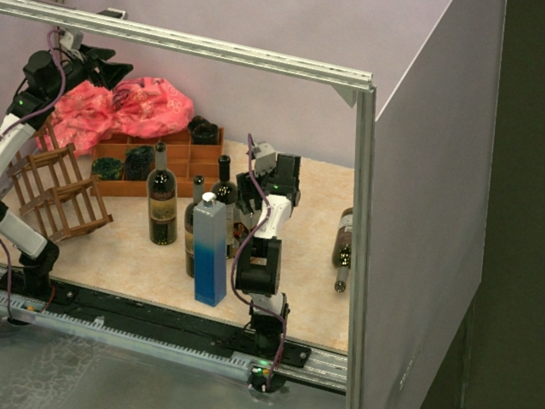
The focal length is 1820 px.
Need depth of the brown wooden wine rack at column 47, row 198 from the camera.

The camera is 14.7ft from the brown wooden wine rack at column 47, row 198.

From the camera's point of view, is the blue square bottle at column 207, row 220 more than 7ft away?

yes

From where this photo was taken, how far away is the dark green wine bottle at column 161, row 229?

It's about 15.1ft away.

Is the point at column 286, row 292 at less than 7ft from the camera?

no

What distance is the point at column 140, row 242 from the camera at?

Somewhere near 15.3ft.

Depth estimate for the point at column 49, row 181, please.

16.0ft from the camera.

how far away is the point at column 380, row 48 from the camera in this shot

Somewhere near 15.4ft.

